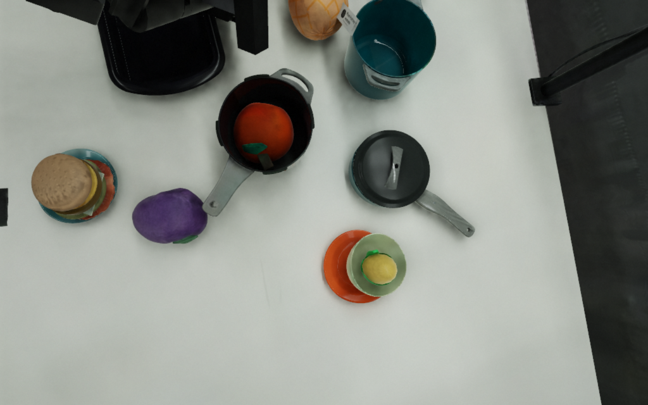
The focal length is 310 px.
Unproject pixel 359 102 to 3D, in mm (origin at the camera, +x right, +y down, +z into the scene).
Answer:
(54, -154, 483)

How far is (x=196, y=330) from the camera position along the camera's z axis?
422 mm

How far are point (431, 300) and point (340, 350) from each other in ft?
0.499

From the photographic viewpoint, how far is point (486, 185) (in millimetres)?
492

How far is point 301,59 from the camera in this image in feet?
1.576

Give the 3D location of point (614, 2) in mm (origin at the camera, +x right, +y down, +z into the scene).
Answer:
(735, -508, 793)

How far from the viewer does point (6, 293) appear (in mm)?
401

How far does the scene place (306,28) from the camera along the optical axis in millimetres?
436

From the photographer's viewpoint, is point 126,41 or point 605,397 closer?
point 126,41

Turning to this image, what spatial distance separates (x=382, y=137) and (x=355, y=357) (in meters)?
0.315

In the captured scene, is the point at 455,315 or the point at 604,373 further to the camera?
the point at 604,373

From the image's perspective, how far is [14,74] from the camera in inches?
16.97

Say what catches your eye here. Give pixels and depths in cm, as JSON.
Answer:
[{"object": "toy hamburger", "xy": [66, 189], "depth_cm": 36.1}, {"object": "red toy tomato", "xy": [263, 142], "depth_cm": 38.5}, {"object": "purple plush toy", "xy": [174, 224], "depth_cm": 37.6}, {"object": "teal pot", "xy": [395, 50], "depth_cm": 49.7}, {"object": "cookware", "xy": [392, 171], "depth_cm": 43.0}]

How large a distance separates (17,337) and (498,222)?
0.682 metres

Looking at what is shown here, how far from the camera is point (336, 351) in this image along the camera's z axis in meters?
0.439

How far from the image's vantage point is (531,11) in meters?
1.025

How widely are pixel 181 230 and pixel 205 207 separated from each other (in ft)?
0.138

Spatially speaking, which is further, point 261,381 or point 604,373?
point 604,373
